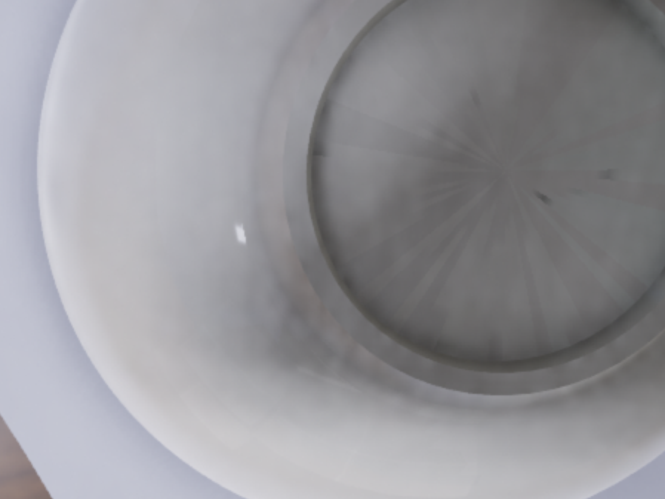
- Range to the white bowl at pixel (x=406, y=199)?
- 12.3 cm
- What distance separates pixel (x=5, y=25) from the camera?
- 17.3 cm
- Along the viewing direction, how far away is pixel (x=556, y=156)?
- 12.6 cm
